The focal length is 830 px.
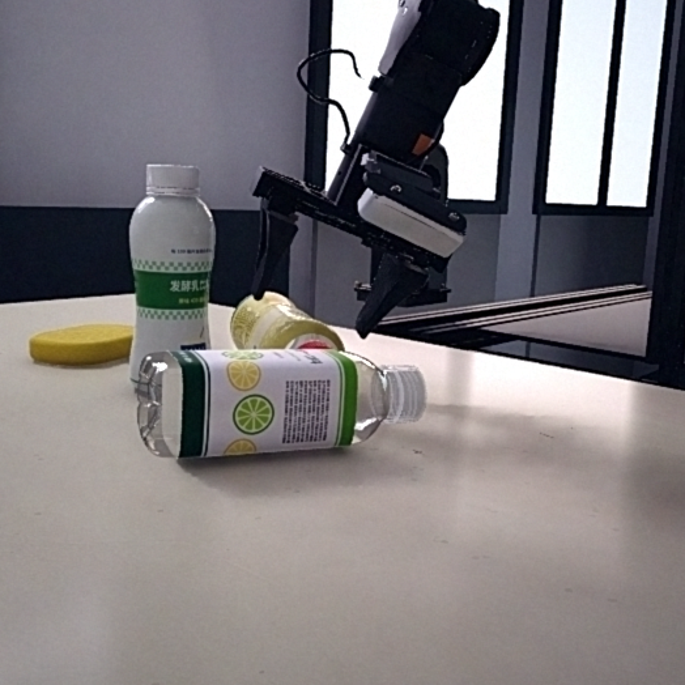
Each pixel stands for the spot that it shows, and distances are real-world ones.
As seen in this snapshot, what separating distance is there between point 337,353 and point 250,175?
1567mm

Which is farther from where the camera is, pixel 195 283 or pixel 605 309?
pixel 605 309

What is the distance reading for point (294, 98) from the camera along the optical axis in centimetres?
210.0

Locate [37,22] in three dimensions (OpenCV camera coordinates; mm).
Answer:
(-572, -600, 1557)

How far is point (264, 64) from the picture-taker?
200.5 centimetres

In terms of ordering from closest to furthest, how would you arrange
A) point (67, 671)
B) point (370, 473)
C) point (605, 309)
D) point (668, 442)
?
1. point (67, 671)
2. point (370, 473)
3. point (668, 442)
4. point (605, 309)

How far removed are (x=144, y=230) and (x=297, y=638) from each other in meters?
0.38

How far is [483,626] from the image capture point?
0.32m

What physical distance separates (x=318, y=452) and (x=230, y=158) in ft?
5.12

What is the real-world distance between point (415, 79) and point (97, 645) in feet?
1.38

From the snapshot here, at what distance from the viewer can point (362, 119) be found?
592 mm

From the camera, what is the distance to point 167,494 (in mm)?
436

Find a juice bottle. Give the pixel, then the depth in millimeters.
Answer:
(200, 396), 471 millimeters

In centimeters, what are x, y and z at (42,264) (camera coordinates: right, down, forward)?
(-58.2, -15.1, 162.0)

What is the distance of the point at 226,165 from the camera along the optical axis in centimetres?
196.3

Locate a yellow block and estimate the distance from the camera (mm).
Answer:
[116, 341], 744 mm

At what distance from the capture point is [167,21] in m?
1.77

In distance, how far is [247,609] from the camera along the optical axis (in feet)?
1.06

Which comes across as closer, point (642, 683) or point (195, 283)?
point (642, 683)
